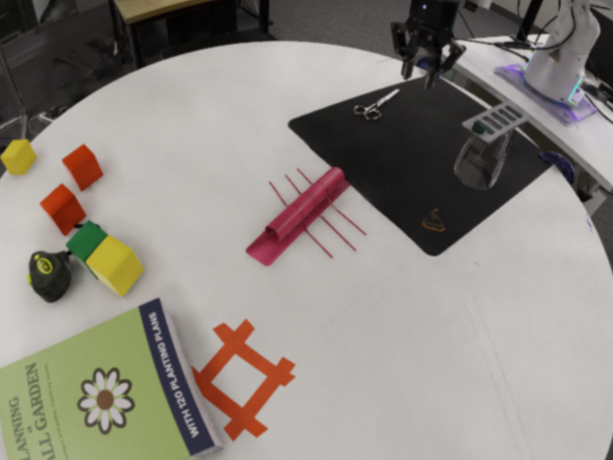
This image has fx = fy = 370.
State how much farther from the camera the magenta long holder at pixel x=268, y=253 is than the green book at pixel x=125, y=421. Report lengths in millimeters.

178

Check: the black mat at pixel x=391, y=148 nearer than 1000 mm to camera? Return a boolean.

True

Find which of the orange-red flat lattice at pixel x=238, y=345 and the lone yellow cube at pixel x=21, y=152 lies farther from the camera.

lone yellow cube

Range to pixel x=182, y=103, in millimeters?

716

Quick one: depth of pixel x=267, y=183, in millimeters?

577

Estimate the camera's range to pixel x=277, y=146. Report lengths in millimeters.

633

Let me check the distance from pixel x=583, y=153 to the green book at pixel x=125, y=421. Report lengths in millimeters.

943

